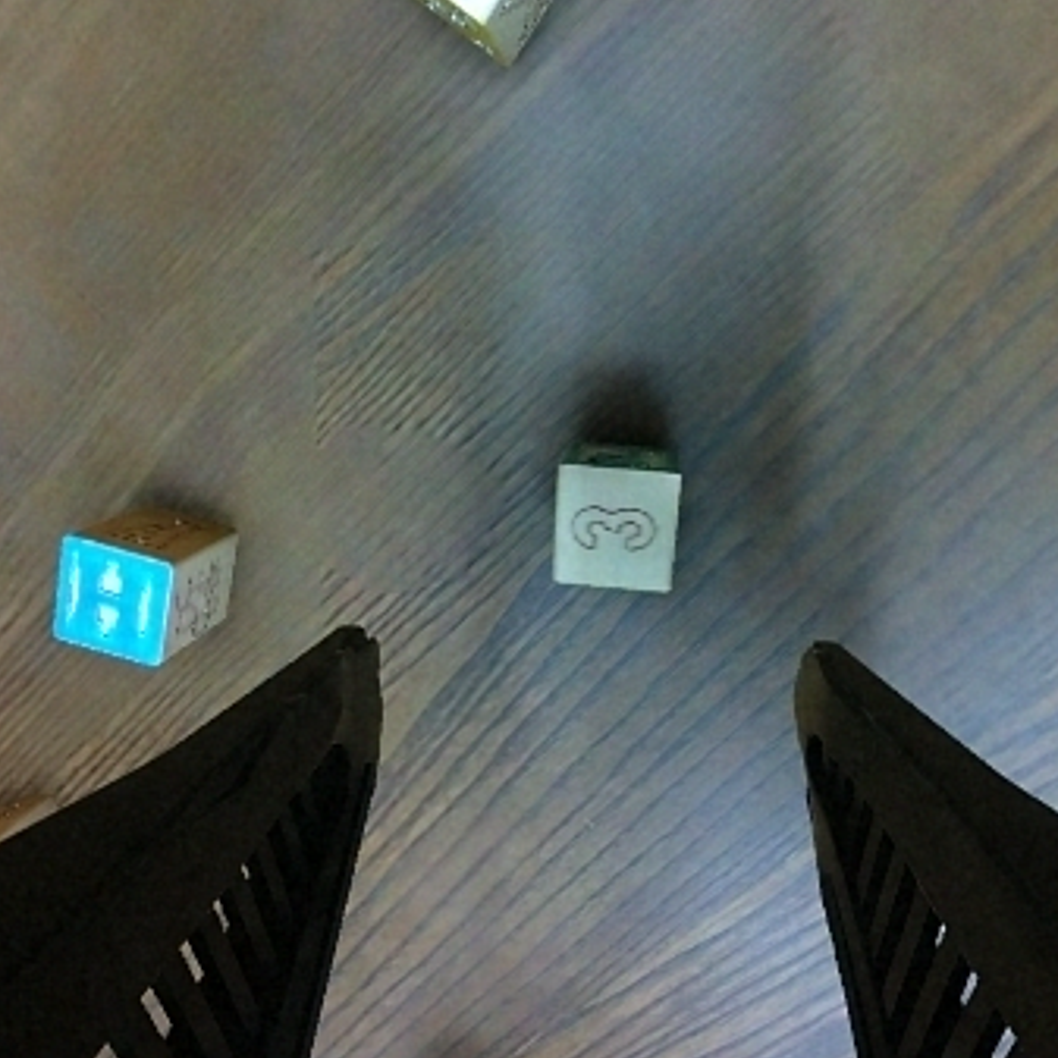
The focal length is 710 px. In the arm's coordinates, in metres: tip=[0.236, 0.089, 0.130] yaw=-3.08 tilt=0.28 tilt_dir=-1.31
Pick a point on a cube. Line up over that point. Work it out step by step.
Cube: pixel (623, 488)
Where the gripper would land: (615, 521)
Error right in the image ≈ 0.002 m
Error up in the image ≈ 0.009 m
Image right, in the arm's axes = (cos(yaw), sin(yaw)) = (cos(-3.08), sin(-3.08)) = (-0.998, -0.062)
Image up, in the arm's axes = (-sin(yaw), cos(yaw)) = (0.062, -0.998)
Move = error right × image right + error up × image up = 0.002 × (-0.998, -0.062) + 0.009 × (0.062, -0.998) = (-0.001, -0.009) m
Target = tip + move = (0.236, 0.089) + (-0.001, -0.009) = (0.235, 0.080) m
Distance to move = √((-0.001)² + (-0.009)²) = 0.009 m
Lined up before moving (within 0.02 m)? 0.009 < 0.02, so yes
